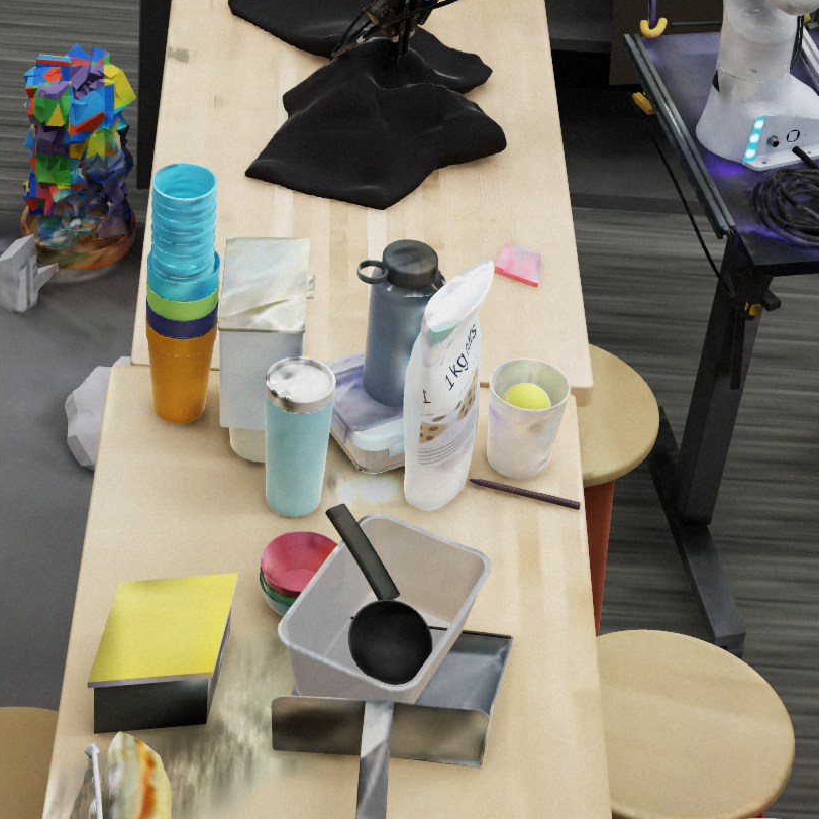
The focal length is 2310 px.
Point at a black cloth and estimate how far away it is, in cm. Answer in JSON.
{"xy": [422, 118], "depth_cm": 336.7}
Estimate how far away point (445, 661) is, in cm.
260.8
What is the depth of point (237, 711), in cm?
254.0
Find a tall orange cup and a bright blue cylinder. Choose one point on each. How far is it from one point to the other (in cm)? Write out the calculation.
Tall orange cup: pixel (176, 360), depth: about 281.9 cm
Bright blue cylinder: pixel (173, 188), depth: about 274.8 cm
Offset across the image: about 20.6 cm
Depth offset = 281.9 - 274.8 = 7.1 cm
Total distance = sqrt(offset across the image^2 + depth offset^2) = sqrt(20.6^2 + 7.1^2) = 21.8 cm
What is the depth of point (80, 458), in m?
4.298
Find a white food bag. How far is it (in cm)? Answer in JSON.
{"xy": [451, 361], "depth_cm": 268.8}
